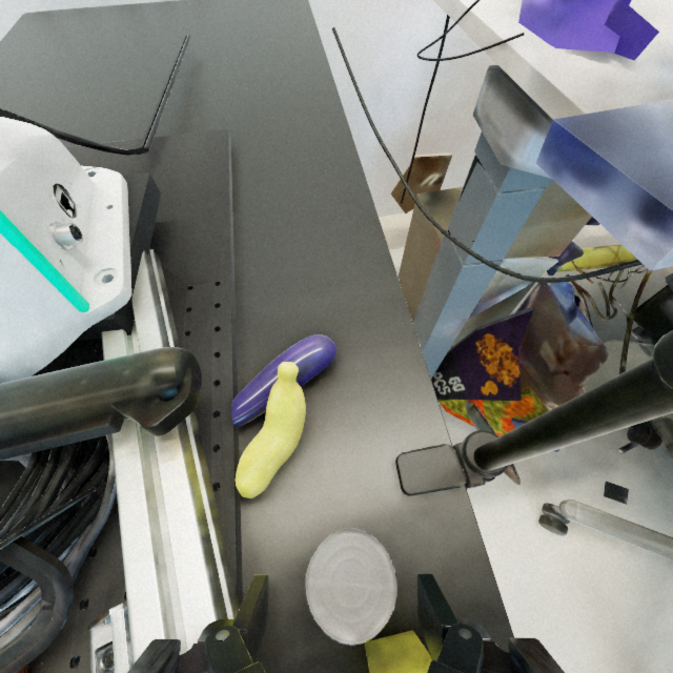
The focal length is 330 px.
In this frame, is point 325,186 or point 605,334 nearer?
point 325,186

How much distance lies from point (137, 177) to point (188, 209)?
6.3 centimetres

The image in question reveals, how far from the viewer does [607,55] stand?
0.316 metres

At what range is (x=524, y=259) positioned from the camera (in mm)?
740

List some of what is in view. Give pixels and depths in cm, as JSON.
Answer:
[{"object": "grey cylinder", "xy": [334, 583], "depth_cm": 15.7}, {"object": "yellow banana", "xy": [250, 468], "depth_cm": 21.3}]

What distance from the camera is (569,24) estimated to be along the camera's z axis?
327mm

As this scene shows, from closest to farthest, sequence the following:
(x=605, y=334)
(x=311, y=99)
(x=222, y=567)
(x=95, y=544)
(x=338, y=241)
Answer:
(x=222, y=567)
(x=95, y=544)
(x=338, y=241)
(x=311, y=99)
(x=605, y=334)

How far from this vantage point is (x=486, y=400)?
73.8 centimetres

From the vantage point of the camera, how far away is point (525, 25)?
13.84 inches

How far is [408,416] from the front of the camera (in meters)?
0.259

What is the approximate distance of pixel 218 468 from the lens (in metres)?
0.231

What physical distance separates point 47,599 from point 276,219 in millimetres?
346

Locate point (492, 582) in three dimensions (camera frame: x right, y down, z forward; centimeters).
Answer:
(9.7, 15.3, 20.6)

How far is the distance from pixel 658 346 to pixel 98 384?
236mm

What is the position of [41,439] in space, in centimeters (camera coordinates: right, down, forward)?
(-16.2, 5.6, 18.1)

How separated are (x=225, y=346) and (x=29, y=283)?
127 millimetres

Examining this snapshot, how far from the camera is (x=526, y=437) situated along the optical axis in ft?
0.539

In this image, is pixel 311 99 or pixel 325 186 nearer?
pixel 325 186
